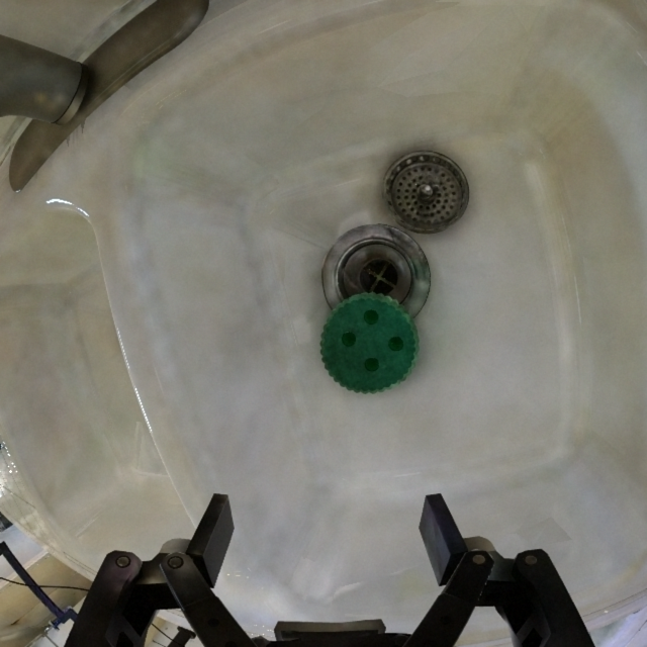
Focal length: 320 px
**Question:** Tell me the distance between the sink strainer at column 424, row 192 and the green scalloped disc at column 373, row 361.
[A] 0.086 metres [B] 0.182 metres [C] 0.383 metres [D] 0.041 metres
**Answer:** [B]

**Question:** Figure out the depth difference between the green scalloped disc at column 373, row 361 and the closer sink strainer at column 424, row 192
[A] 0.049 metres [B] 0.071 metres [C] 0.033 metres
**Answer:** [B]

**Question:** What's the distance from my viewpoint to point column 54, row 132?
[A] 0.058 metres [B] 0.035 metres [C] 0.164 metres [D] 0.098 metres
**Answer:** [C]

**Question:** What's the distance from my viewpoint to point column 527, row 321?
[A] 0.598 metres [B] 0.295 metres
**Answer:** [B]

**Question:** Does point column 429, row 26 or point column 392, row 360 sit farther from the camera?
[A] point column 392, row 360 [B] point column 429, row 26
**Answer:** [A]

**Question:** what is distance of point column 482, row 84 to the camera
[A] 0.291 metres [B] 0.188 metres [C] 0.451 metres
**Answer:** [B]

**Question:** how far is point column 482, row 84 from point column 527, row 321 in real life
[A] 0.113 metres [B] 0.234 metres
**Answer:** [B]

